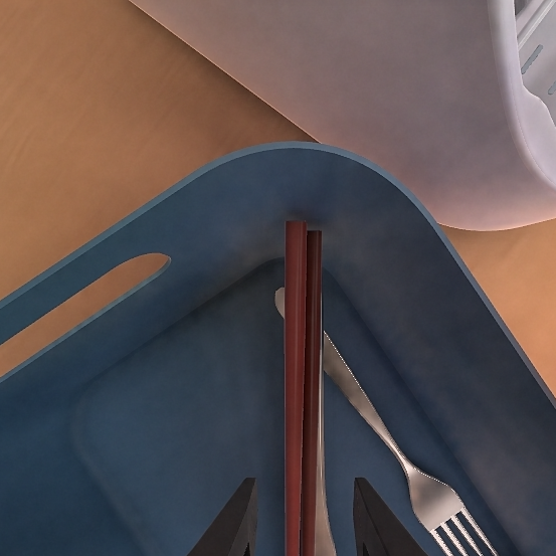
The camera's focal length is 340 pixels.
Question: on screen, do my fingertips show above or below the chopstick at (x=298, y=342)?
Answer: Below

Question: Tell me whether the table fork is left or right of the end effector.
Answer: Right

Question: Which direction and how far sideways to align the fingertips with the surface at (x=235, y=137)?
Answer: 1.3 in to the left

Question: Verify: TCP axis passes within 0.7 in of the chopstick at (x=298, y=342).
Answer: No

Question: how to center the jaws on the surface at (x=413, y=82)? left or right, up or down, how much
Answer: 1.0 in to the right, then 4.2 in up

